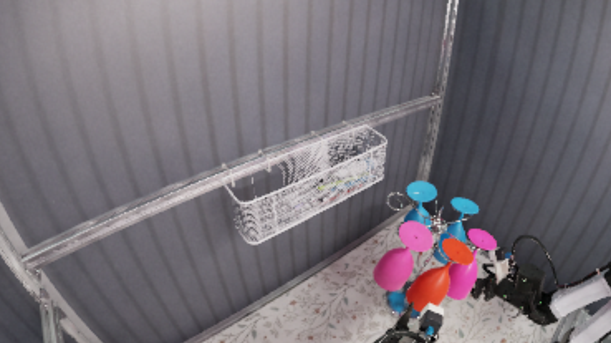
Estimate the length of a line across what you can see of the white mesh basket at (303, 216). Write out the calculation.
Actual size ≈ 14.4 cm
Edge pixels: (298, 149), (322, 211)
Size in the image = √((322 − 298)² + (211 − 149)²) = 66 px
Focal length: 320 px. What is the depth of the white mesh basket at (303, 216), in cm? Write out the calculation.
Depth = focal length × actual size ÷ size in the image = 320 × 14.4 ÷ 66 = 69.8 cm
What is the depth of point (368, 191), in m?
1.05
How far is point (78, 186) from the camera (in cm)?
42.5
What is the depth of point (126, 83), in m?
0.41
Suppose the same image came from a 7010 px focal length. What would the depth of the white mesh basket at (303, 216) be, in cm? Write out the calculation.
Depth = focal length × actual size ÷ size in the image = 7010 × 14.4 ÷ 66 = 1529.5 cm
